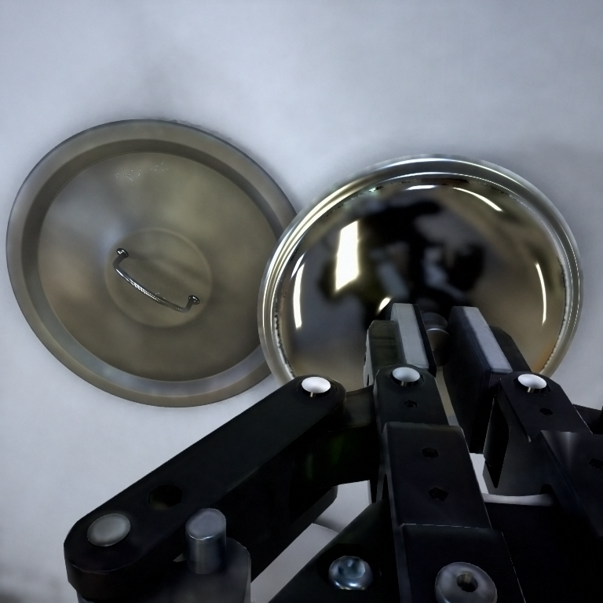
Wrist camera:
Q: Relative to my fingertips, how far to the side is the silver lid seen at [111, 283]? Answer in centimetres.
A: Lining my fingers up with the silver lid seen at [111, 283] takes a sideways move of 9.9 centimetres left.
Q: What up/down adjustment of the end effector, in its own frame, centers it on the silver lid seen at [111, 283]? Answer in centimetres.
A: The tool-frame vertical offset from the gripper line to the silver lid seen at [111, 283] comes out to 0.1 centimetres up.
Q: From the fingertips, how far forward (along the gripper axis) is the silver lid seen at [111, 283]? Answer in centimetres.
A: The silver lid seen at [111, 283] lies ahead of the gripper tips, along the gripper axis, by 3.2 centimetres.
